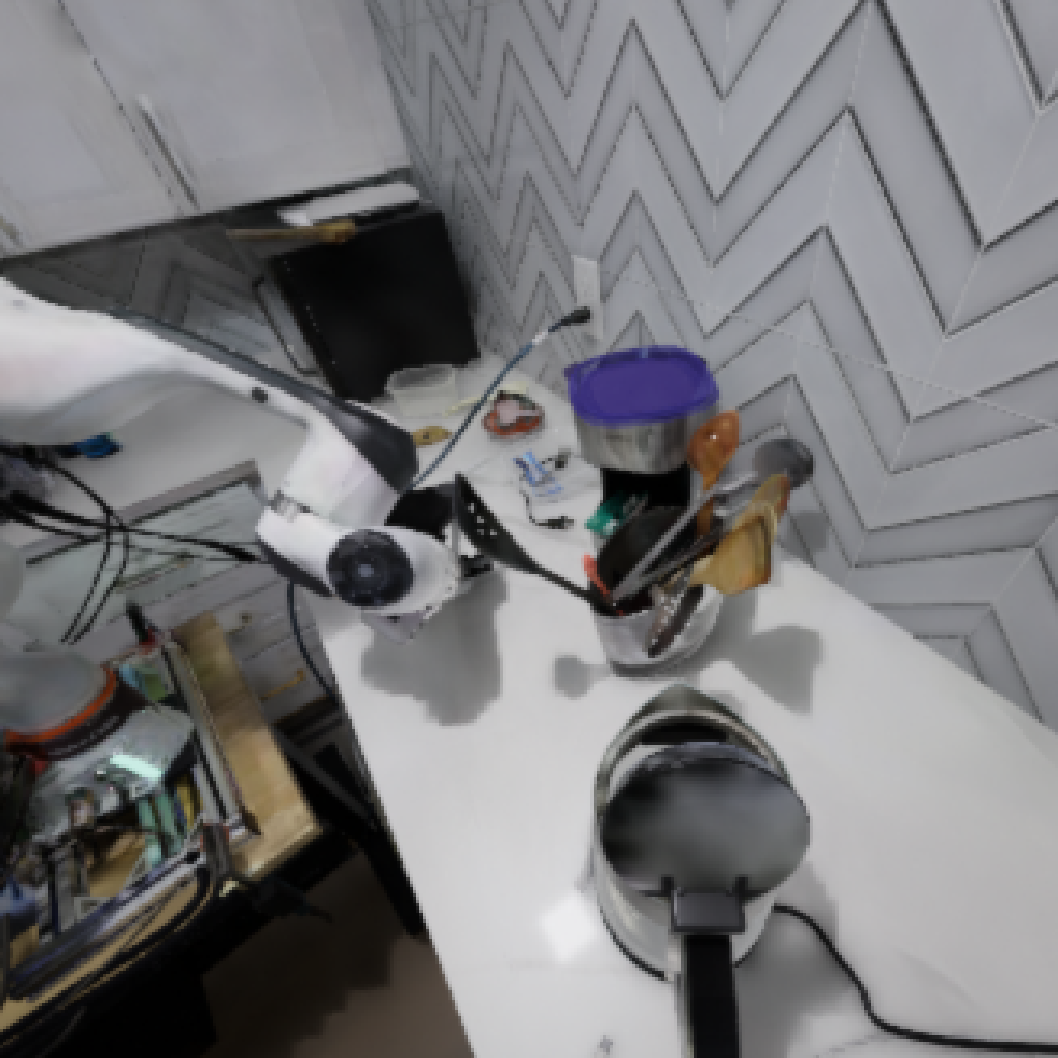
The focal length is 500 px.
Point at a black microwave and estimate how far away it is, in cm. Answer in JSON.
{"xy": [372, 330], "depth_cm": 109.6}
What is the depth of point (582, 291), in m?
0.859
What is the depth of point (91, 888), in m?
0.699
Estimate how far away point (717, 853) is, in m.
0.249
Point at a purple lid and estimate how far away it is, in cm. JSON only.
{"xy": [656, 391], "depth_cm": 59.8}
